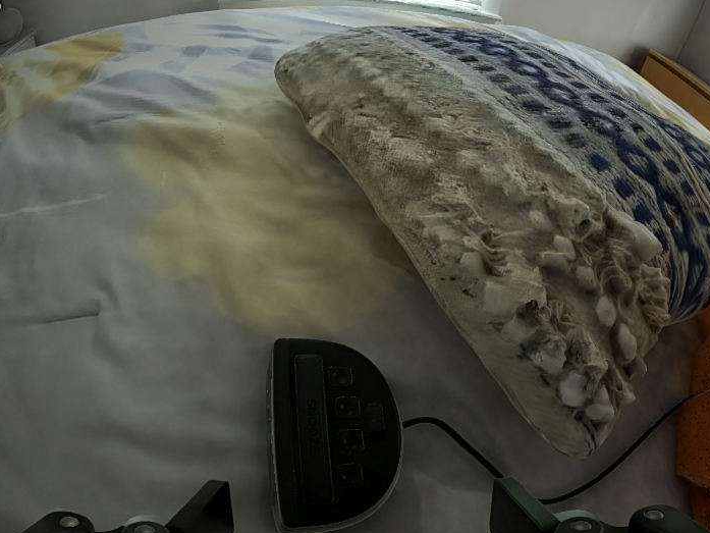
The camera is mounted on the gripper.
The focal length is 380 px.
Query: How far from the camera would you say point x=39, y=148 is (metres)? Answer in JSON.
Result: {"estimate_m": 0.341}
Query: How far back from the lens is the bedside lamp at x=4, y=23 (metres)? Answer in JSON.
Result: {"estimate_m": 0.656}
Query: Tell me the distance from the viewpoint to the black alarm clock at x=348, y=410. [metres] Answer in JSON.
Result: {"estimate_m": 0.165}
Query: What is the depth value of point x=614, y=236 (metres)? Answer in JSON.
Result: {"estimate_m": 0.169}
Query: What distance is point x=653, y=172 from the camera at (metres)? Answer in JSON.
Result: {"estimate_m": 0.209}
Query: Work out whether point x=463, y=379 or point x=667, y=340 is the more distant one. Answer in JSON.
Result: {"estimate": "point x=667, y=340"}
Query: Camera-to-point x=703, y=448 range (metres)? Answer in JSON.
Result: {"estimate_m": 0.164}
